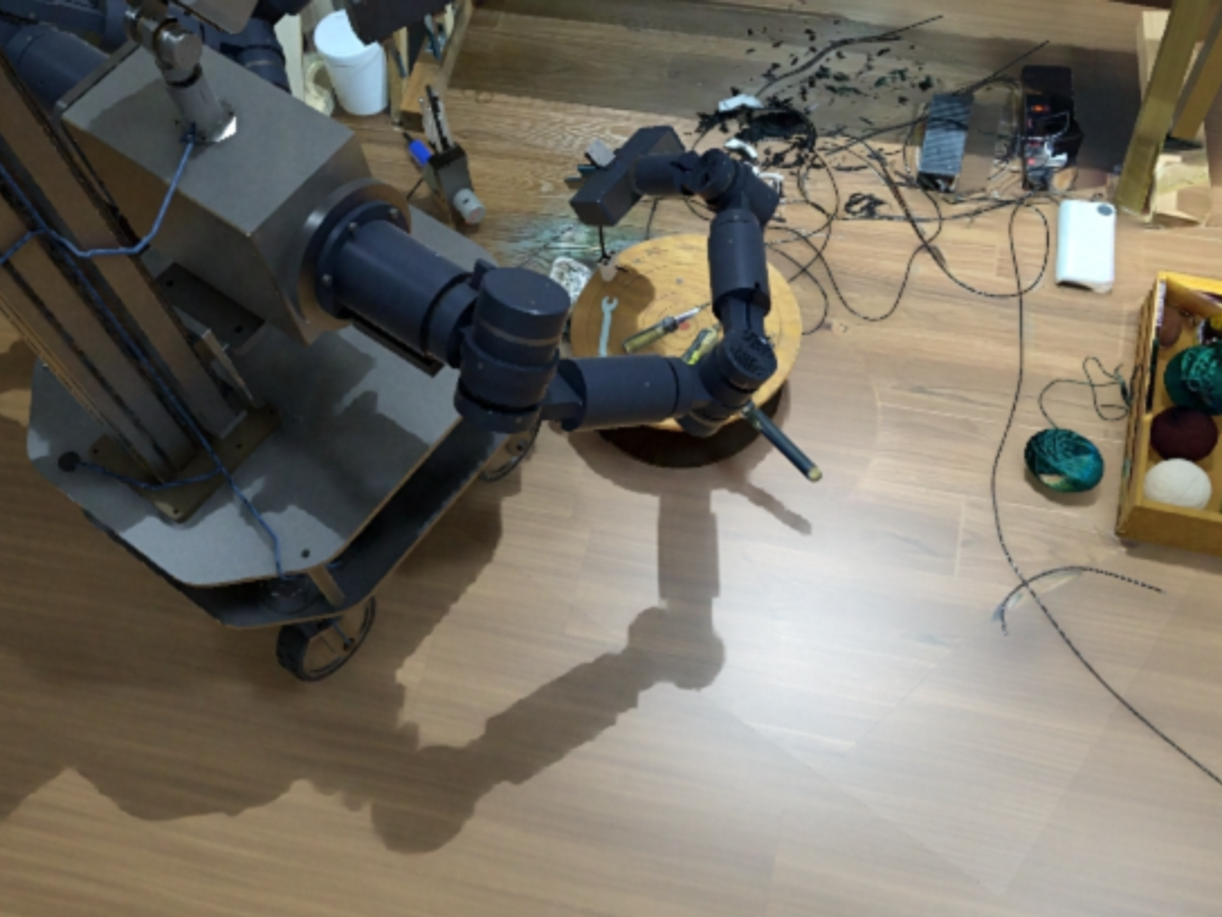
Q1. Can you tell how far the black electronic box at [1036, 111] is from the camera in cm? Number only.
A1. 220

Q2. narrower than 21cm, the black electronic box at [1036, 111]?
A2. Yes.

